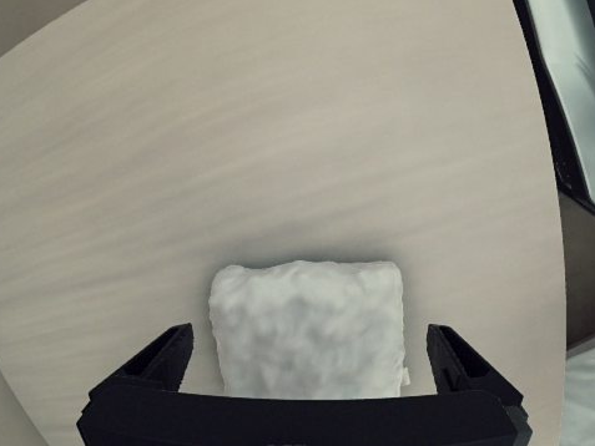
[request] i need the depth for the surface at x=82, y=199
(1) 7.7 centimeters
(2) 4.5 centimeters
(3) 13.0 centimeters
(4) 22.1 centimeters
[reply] 4
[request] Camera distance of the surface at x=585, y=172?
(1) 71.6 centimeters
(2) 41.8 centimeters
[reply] 2
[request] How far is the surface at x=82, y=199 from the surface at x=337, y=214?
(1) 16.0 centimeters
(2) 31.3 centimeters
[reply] 1
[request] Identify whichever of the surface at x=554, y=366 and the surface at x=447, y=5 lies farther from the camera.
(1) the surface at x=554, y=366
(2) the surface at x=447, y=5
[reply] 1
